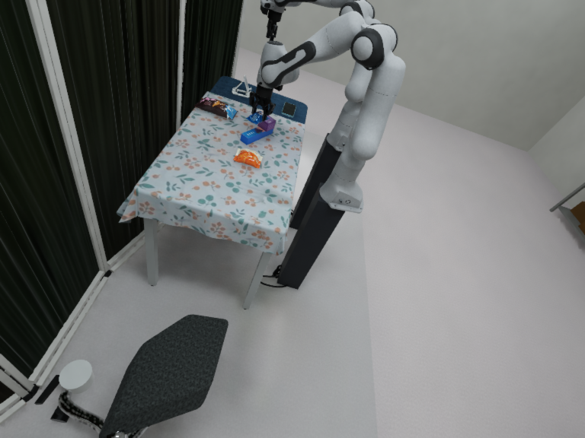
What's the camera's distance to point (x=282, y=1) (feet)?

5.0 feet.

Point (x=402, y=331) further away than point (x=446, y=271)? True or false?

False.

Check: point (x=34, y=76) nearer than 1 foot to camera? True or false?

False.

What's the front-to-back distance from point (x=244, y=104) to point (x=385, y=189), relative to the camera (feet)?

4.0 feet.

Estimate depth: point (x=146, y=245). Use feet.

4.7 feet.

What distance separates point (x=146, y=245) from point (x=34, y=76) (feet)?

2.6 feet.

In the actual world, point (x=402, y=331) is how far from point (x=244, y=104) (feet)?

5.6 feet.

What's the 3D distance point (x=282, y=1) to point (x=385, y=189) (feet)?

6.4 feet.

